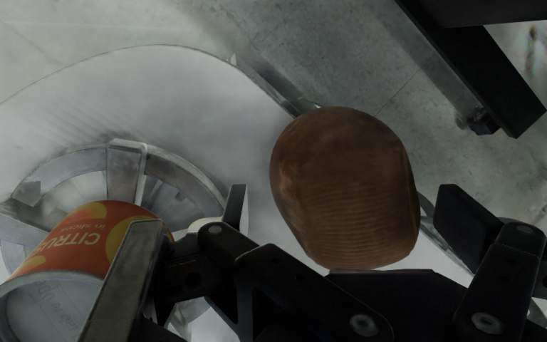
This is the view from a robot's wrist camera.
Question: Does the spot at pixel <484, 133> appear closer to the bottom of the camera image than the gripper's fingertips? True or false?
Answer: False.

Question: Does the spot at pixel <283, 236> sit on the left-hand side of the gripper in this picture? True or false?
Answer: true

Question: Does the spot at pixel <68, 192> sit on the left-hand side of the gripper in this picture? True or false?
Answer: true

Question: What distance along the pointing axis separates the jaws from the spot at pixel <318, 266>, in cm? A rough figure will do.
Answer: 4 cm ahead.

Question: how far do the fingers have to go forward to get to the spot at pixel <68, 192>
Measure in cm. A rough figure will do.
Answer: It's 2 cm.

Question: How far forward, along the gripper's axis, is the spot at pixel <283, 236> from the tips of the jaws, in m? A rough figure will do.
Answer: The spot at pixel <283, 236> is 0.04 m ahead.

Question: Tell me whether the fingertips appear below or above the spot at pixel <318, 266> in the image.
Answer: The fingertips appear above the spot at pixel <318, 266> in the image.

